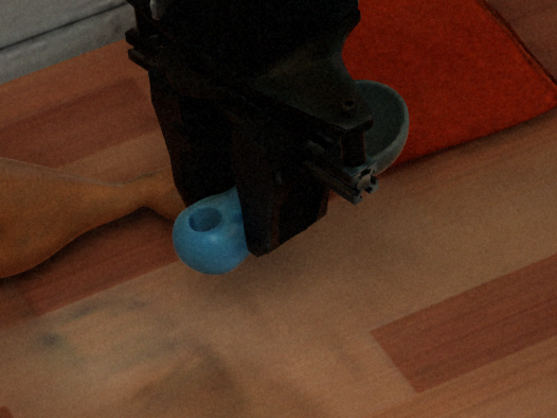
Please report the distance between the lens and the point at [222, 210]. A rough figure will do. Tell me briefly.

I'd estimate 95 cm.

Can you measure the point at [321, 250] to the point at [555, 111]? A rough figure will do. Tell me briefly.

10 cm or so.

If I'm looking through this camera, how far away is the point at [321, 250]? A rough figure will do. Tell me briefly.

The depth is 100 cm.

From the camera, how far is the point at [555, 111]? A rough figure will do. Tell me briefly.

Roughly 104 cm from the viewpoint.

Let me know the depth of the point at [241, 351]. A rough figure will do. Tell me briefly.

I'd estimate 97 cm.

